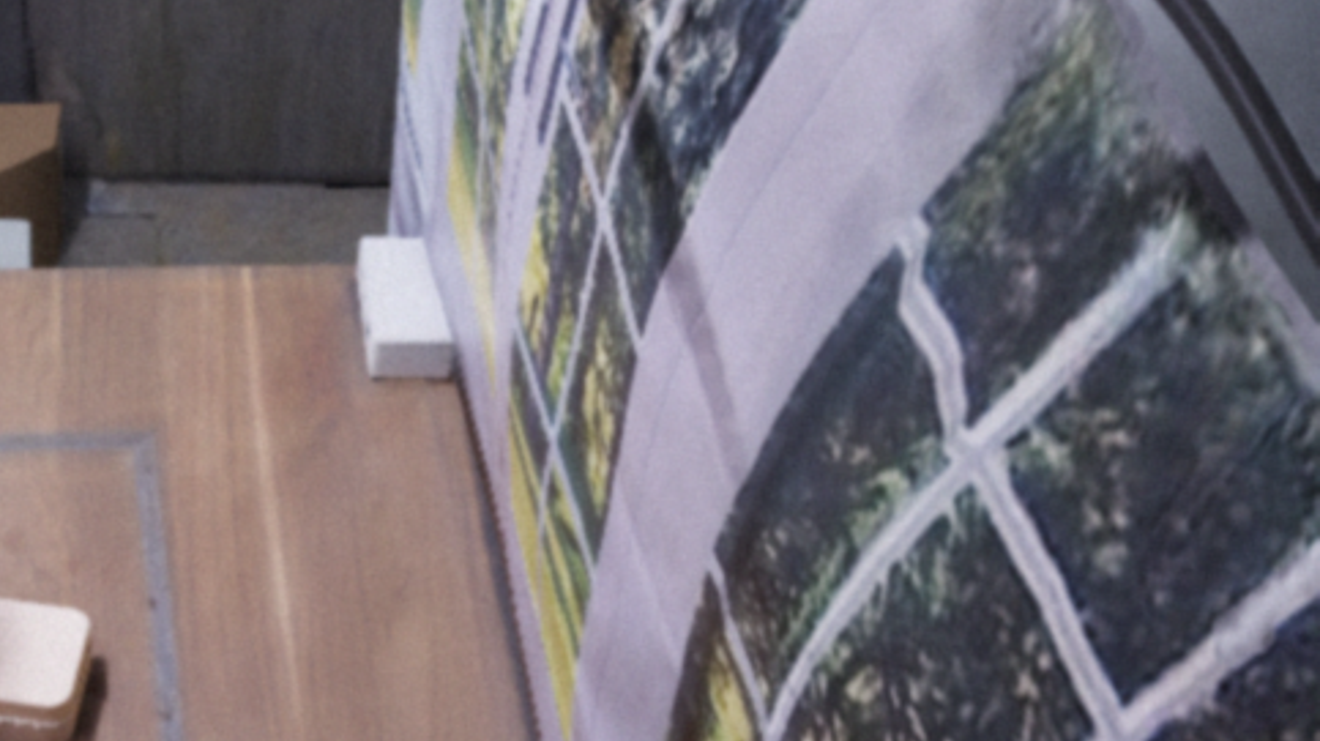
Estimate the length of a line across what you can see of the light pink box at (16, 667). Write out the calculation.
Physical size ≈ 10.8 cm
Opposite edges: (6, 740), (26, 601)
Apparent size = sqrt((26 - 6)^2 + (740 - 601)^2) = 140 px
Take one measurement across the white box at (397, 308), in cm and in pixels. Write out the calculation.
Physical size ≈ 6.9 cm
Opposite edges: (361, 313), (439, 303)
Apparent size = sqrt((439 - 361)^2 + (313 - 303)^2) = 79 px
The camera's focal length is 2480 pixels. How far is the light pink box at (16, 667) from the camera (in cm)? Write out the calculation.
Depth = focal length * physical size / apparent size = 2480 * 10.8 / 140 = 191.3 cm
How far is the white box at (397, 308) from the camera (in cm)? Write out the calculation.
Depth = focal length * physical size / apparent size = 2480 * 6.9 / 79 = 216.6 cm
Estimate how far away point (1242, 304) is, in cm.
87.7
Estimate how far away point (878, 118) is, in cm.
113.5
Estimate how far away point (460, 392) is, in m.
2.129
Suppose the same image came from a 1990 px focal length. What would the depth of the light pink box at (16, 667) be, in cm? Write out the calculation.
Depth = focal length * physical size / apparent size = 1990 * 10.8 / 140 = 153.5 cm
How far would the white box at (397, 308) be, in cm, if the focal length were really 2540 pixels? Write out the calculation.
Depth = focal length * physical size / apparent size = 2540 * 6.9 / 79 = 221.8 cm
